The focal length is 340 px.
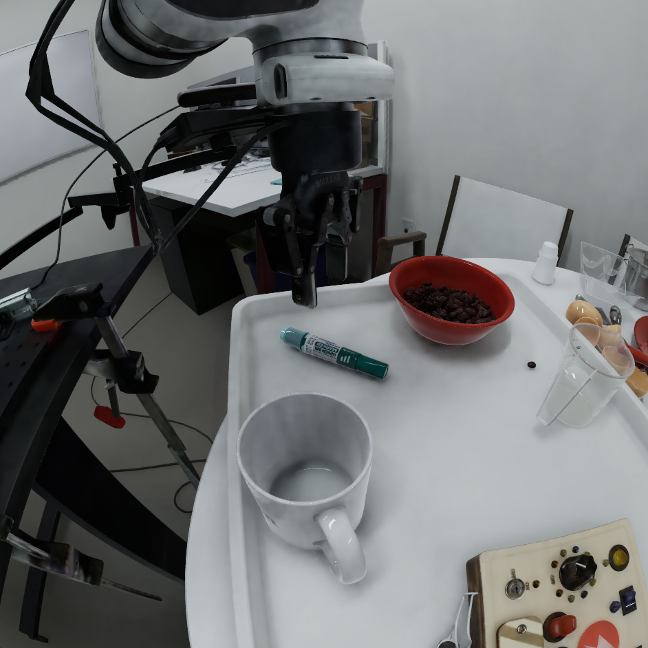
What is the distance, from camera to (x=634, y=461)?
22.8cm

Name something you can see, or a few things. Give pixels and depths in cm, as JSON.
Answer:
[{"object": "white mug", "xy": [295, 461], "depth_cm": 26.1}, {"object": "wooden control box", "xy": [519, 598], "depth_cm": 14.1}, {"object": "clear measuring cup", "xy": [592, 373], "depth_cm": 22.6}, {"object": "clear plastic egg carton", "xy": [611, 276], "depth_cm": 50.4}, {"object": "green marker", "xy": [341, 352], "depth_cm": 36.1}]

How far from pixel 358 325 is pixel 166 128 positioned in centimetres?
31.7

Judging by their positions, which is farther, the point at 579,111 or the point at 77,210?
the point at 579,111

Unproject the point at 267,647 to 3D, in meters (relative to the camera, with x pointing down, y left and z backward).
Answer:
(0.211, 0.035, -0.144)

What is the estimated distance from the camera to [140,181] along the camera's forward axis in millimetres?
245

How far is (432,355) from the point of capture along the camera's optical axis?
1.248ft

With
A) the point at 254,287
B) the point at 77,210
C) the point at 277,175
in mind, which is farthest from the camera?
the point at 254,287

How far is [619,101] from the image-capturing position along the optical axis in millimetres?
579

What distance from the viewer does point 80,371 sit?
23.5cm

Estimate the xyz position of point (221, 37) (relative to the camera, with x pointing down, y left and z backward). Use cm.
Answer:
(-17.5, 6.0, -14.5)

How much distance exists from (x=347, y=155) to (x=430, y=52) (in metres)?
1.221

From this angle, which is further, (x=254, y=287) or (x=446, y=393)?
(x=254, y=287)

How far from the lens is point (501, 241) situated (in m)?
1.034

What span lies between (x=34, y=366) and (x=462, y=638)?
396 millimetres

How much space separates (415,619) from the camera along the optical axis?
0.163 meters

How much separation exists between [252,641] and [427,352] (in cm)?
34.0

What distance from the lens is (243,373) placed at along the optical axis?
0.343m
